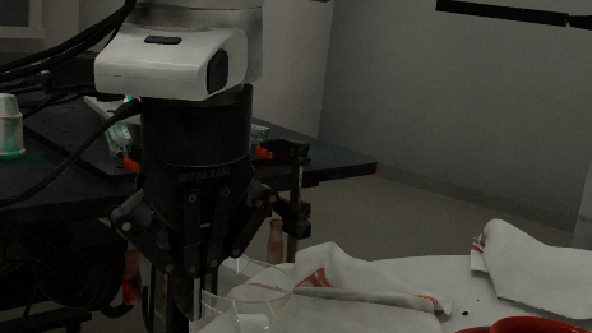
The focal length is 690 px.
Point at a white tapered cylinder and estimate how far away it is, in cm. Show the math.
Pixel: (1, 124)
Edge pixels: (2, 93), (2, 159)
Size in pixels = 159 - 93 = 66 px
Real size ~ 8.2 cm
Distance = focal length * real size / size in pixels = 690 * 8.2 / 66 = 85.7 cm
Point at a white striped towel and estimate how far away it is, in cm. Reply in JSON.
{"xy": [532, 283], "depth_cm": 78.0}
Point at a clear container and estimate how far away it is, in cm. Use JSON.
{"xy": [248, 306], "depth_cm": 49.2}
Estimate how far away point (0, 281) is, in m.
1.384
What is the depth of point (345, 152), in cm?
109.3
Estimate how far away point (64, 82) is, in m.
0.473
